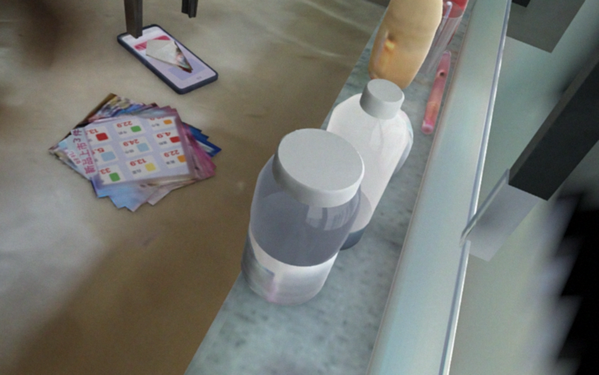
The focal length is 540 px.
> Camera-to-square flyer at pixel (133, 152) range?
69.7 centimeters
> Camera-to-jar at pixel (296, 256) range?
36.0 centimeters
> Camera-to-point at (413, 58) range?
59.7 centimeters
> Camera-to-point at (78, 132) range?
70.0 centimeters
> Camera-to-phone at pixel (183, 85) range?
80.2 centimeters
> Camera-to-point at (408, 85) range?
65.1 centimeters
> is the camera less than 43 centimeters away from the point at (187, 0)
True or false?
False
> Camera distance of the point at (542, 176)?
36.9 centimeters
